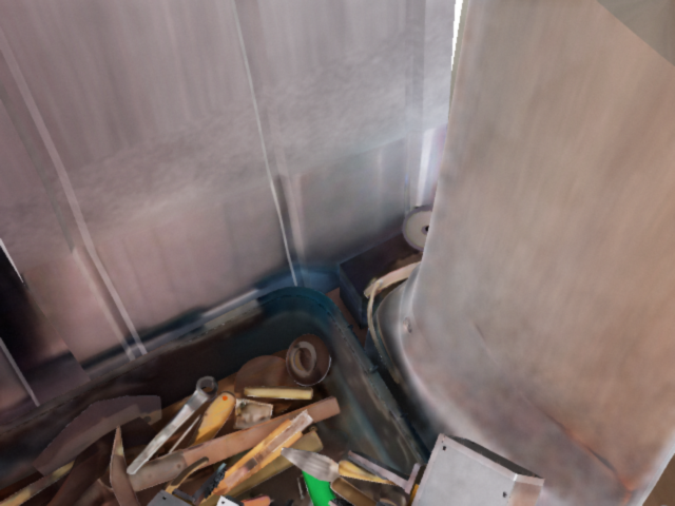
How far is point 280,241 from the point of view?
3.844 feet

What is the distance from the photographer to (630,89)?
504 millimetres

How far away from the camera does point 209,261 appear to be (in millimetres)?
1119

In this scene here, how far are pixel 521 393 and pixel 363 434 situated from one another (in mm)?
444

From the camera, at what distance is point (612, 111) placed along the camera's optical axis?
0.526 metres

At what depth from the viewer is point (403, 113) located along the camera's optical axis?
1079 millimetres

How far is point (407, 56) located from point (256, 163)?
20.6 centimetres

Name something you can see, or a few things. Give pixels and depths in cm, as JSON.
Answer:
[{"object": "short yellow rod", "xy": [270, 392], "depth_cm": 123.8}, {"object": "silver ring wrench", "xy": [161, 436], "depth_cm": 119.2}, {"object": "thin yellow handle", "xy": [18, 498], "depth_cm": 117.7}, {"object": "orange utility knife", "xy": [259, 456], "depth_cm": 118.1}, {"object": "brown wheel", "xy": [301, 355], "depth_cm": 125.1}]

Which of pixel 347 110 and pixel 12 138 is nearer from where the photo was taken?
pixel 12 138

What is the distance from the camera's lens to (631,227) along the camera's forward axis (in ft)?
1.859

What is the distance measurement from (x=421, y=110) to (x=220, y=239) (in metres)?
0.286

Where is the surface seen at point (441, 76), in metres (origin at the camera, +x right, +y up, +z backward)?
(0.120, 0.205, -1.059)

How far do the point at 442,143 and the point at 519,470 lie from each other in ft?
1.825

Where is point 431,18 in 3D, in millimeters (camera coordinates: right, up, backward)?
(100, 248, -965)

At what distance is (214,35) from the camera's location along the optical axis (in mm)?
821

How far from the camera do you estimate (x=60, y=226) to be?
920 mm

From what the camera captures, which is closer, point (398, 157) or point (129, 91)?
point (129, 91)

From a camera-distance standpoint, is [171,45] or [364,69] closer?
[171,45]
